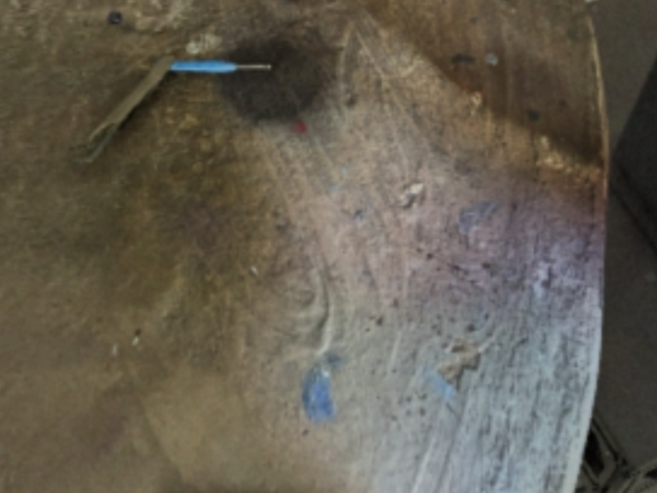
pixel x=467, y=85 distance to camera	994 mm
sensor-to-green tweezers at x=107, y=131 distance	944 mm
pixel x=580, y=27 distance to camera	1030 mm
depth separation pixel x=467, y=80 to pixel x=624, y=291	617 mm
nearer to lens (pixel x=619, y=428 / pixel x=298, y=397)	pixel x=298, y=397
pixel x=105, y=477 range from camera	828 mm
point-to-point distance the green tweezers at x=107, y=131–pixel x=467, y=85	253 mm
